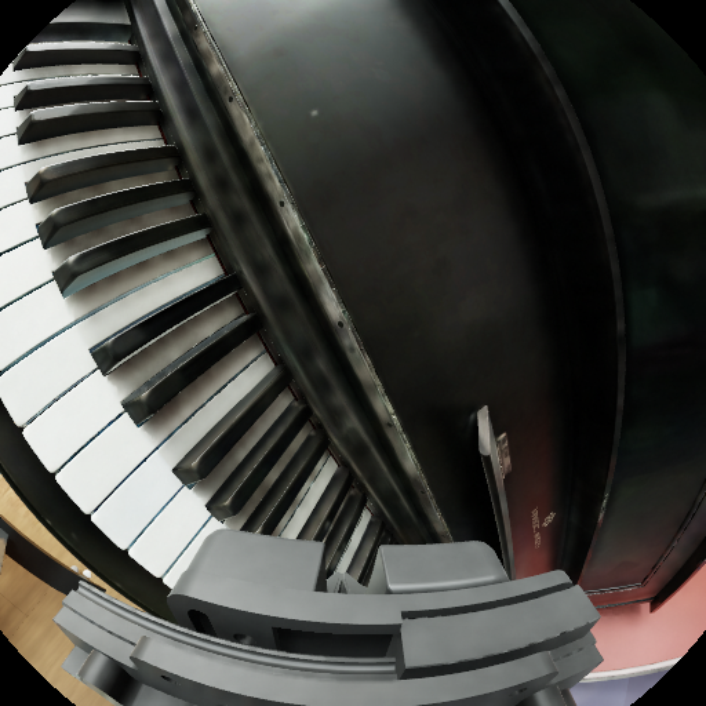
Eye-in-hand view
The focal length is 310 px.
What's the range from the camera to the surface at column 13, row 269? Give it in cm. about 7.0 centimetres
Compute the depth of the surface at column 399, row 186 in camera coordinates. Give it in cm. about 14.7 centimetres
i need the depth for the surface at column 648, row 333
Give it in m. about 0.213 metres
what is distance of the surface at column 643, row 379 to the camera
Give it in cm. about 23.5 centimetres
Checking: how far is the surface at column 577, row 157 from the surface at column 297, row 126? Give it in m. about 0.169 metres
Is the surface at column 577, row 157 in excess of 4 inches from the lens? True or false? true
